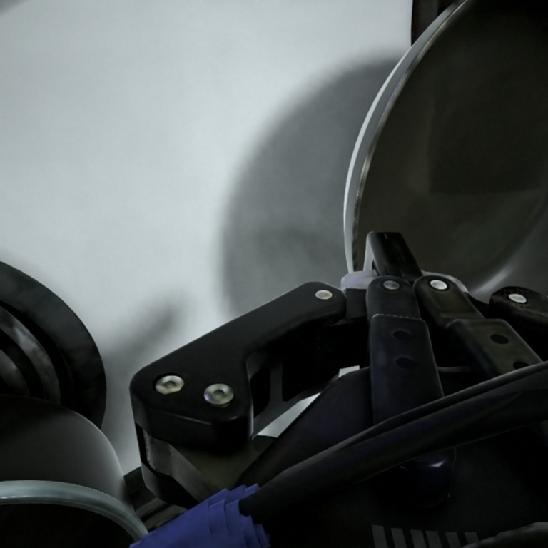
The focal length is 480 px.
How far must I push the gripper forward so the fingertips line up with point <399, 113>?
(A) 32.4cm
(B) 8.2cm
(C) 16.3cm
B

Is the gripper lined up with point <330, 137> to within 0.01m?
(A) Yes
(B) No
B

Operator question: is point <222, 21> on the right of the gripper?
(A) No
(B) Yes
A

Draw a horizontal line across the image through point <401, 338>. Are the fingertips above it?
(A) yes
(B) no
A

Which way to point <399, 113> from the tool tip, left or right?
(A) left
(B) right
B

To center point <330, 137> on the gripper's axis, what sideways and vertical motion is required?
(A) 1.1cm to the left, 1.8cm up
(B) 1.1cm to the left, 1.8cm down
A

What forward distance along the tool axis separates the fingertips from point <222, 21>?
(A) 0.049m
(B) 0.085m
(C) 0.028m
B

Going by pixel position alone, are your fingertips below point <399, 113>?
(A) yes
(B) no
A

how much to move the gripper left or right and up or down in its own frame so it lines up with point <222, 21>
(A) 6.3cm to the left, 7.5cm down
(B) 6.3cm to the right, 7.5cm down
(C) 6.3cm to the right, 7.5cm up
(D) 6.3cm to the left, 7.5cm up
D

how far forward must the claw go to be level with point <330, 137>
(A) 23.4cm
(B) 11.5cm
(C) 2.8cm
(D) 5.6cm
B

